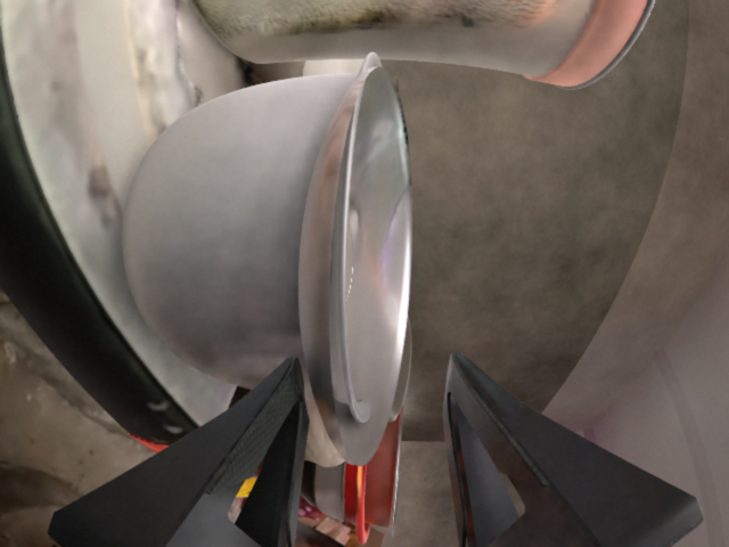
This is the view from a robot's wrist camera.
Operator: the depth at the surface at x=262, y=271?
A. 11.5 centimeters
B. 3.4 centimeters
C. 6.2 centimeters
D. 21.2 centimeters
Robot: A
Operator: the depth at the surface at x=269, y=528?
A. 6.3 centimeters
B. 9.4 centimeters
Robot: A
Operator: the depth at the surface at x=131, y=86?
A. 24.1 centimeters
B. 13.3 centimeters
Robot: B
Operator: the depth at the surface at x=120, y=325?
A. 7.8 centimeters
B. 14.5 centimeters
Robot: B
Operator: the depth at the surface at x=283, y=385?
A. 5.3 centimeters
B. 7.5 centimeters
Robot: B
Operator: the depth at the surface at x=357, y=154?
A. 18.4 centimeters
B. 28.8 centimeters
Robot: A
